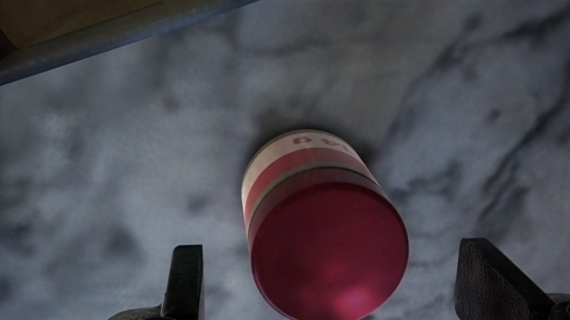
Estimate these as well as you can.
How far from the camera would you say the small jar at [345, 264] is? approximately 17.2 centimeters
Find out if the surface at [50, 253] is farther than 9.6 centimeters from the camera
Return a boolean. true
Compute the depth of the surface at [340, 23] in camera coordinates. approximately 20.5 centimeters
Which sits in front relative to the camera, the surface at [408, 133] or the surface at [372, 197]? the surface at [372, 197]
